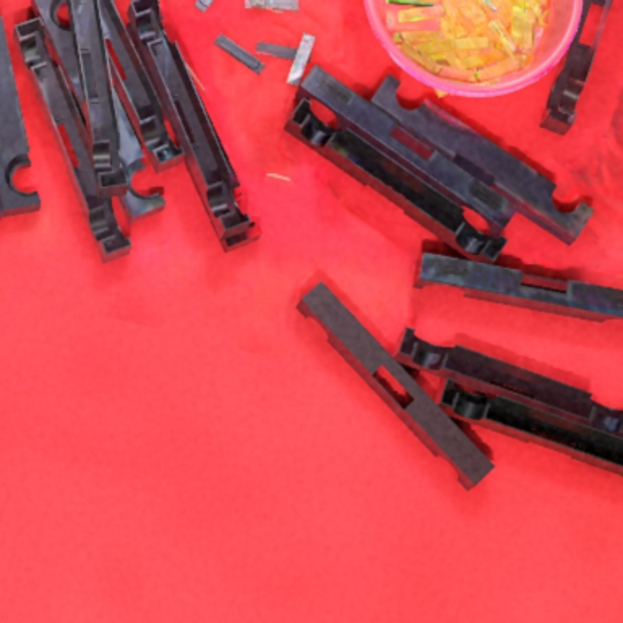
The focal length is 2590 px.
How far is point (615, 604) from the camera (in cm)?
196.3
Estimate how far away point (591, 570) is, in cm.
196.7
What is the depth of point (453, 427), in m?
1.947
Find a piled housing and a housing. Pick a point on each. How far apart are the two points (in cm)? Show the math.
Piled housing: at (54, 106), depth ~ 199.3 cm
Housing: at (341, 330), depth ~ 195.3 cm
Offset in the image plane ~ 27.9 cm
Depth offset = 199.3 - 195.3 = 4.0 cm
Distance = sqrt(offset in the image plane**2 + depth offset**2) = sqrt(27.9**2 + 4.0**2) = 28.2 cm
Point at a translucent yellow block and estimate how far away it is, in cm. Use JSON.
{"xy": [450, 15], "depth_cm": 203.1}
